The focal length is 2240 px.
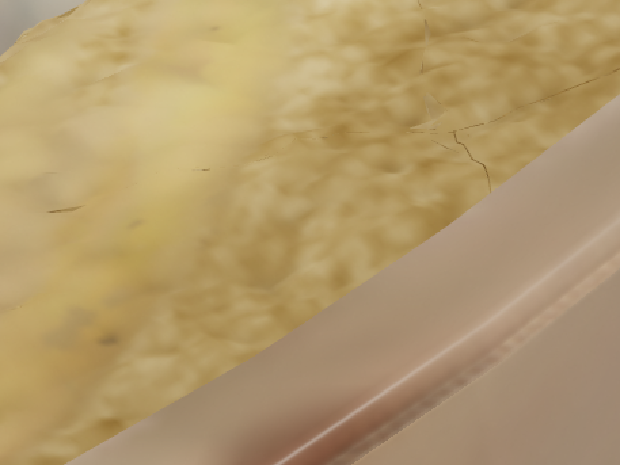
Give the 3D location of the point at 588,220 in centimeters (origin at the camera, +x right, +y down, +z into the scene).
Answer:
(1.4, -0.1, 11.6)

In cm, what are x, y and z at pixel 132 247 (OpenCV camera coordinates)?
(-2.0, 0.2, 24.8)

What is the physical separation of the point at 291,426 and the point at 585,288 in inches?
0.69

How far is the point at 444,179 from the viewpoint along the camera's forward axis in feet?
0.82

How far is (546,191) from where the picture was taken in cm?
11.8

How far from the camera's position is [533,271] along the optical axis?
115mm

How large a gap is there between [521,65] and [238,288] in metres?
0.05

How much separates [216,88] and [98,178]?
0.82 inches

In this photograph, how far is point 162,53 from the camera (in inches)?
11.01

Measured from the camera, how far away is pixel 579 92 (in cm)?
25.9

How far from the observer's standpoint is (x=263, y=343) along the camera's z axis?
0.23m

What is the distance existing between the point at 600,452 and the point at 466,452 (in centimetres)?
1.1

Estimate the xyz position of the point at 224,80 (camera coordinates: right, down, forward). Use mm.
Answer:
(-10, -19, 273)

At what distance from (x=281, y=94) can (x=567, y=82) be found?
0.113 ft

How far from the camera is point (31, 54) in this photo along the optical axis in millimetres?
282

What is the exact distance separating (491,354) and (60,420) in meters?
0.12

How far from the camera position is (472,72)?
0.26 m

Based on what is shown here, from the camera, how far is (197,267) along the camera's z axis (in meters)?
0.24
